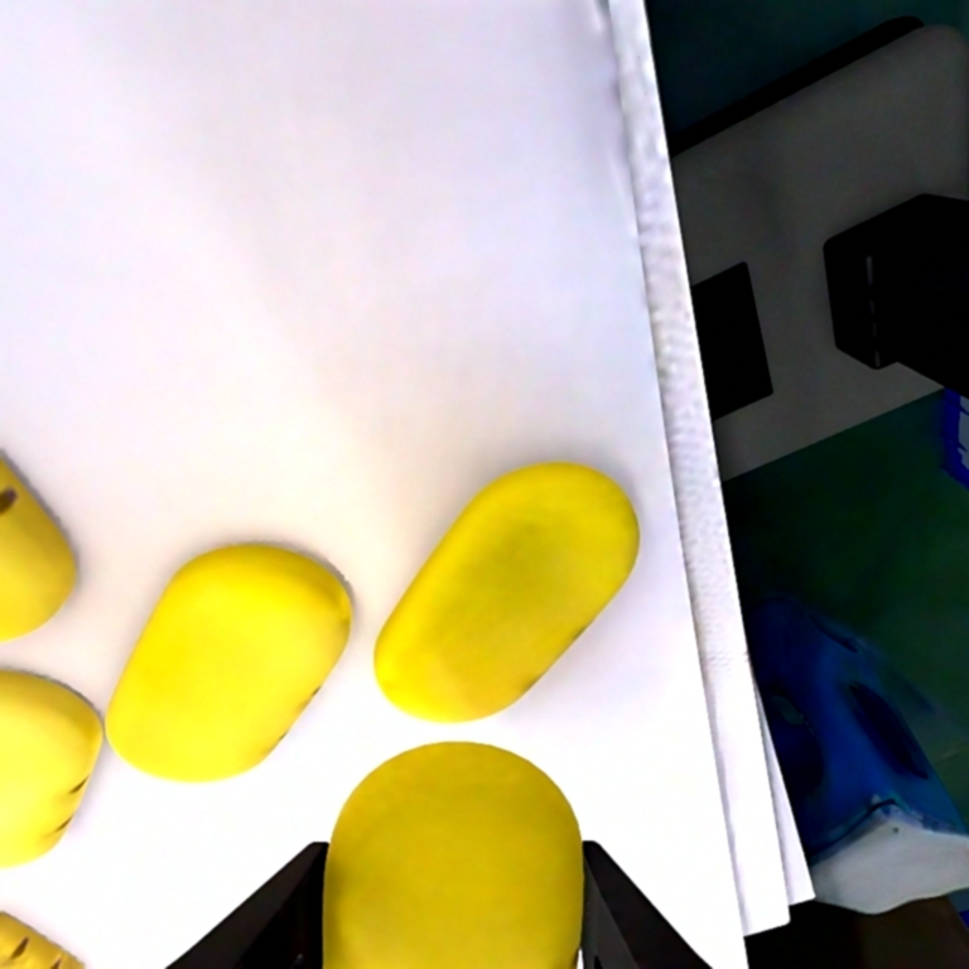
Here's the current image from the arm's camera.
[request] State whether the yellow capsule-shaped block at x=548, y=525 appears left or right of the gripper. Reply in plain English.
[reply] My answer: right.
[request] How much approach distance remains between the fingertips and the yellow capsule-shaped block at x=548, y=525? Reply in plain English.
[reply] Close to 3.0 centimetres.
[request] Teleop check: in the wrist view, should I jog up or down to line up with the yellow capsule-shaped block at x=548, y=525, and how far? Reply in plain English.
[reply] 5.2 centimetres up.
